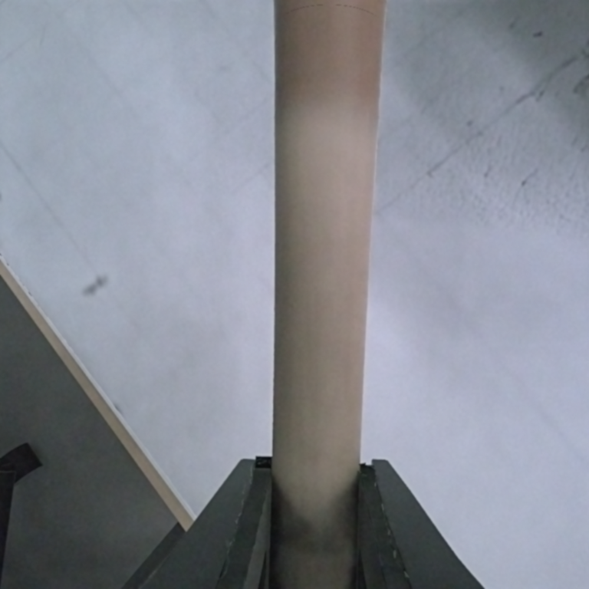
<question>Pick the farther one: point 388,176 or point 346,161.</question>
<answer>Point 388,176.</answer>
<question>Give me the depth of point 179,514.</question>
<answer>22.9 cm.</answer>
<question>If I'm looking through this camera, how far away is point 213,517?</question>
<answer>7.4 cm.</answer>
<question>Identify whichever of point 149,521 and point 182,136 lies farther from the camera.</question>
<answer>Point 149,521.</answer>
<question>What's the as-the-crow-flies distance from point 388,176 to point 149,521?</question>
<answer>82.7 cm.</answer>
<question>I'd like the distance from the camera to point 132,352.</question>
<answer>21.5 cm.</answer>
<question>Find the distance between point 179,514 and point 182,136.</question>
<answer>14.6 cm.</answer>
